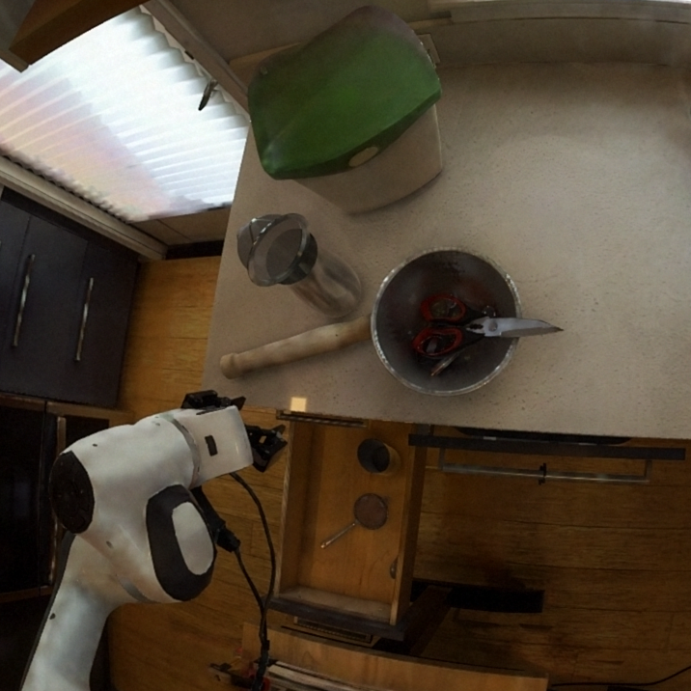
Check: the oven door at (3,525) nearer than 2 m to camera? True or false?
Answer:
true
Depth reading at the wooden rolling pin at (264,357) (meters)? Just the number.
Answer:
0.755
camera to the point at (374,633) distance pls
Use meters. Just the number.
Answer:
0.828
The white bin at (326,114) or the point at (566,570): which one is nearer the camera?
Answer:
white bin at (326,114)
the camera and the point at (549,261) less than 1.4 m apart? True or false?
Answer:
true
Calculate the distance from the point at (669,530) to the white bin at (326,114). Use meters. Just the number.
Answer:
1.493
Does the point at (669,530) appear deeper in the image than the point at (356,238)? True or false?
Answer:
true
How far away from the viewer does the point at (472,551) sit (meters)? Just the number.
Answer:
1.452
